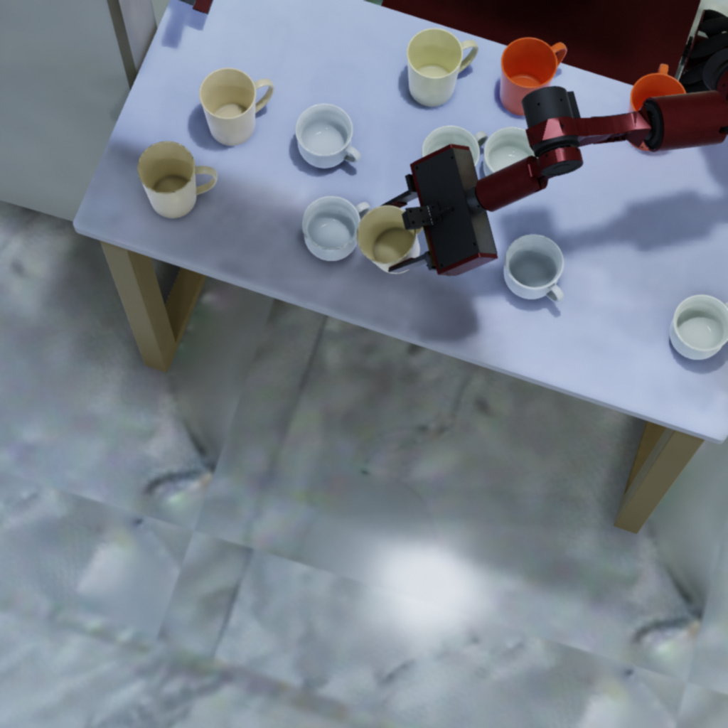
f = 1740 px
Give the 3D distance separating the cream mug at [231, 92] and the orange mug at [532, 71]. Tell me briefly. -> I get 0.45 metres.
Depth estimate for the pale yellow mug at [435, 57], please. Tell me briefly. -> 2.61 metres.
what is distance of the orange mug at [532, 71] to the camera
Tell me briefly. -> Somewhere near 2.61 metres.
Give me the depth of the cream mug at [231, 92]. Tell me briefly. -> 2.58 metres, roughly.
what depth is the white cup at [542, 259] at
Tell me briefly. -> The camera is 2.53 metres from the white cup at [542, 259].
Where along the depth axis is point [470, 44], counting from the camera? Tell me briefly. -> It's roughly 2.54 metres from the lens.
I want to know how far point [667, 62] is from the camera. Tell me briefly. -> Around 3.10 metres.
depth from camera for point [1, 171]
Tell me briefly. -> 3.21 metres.
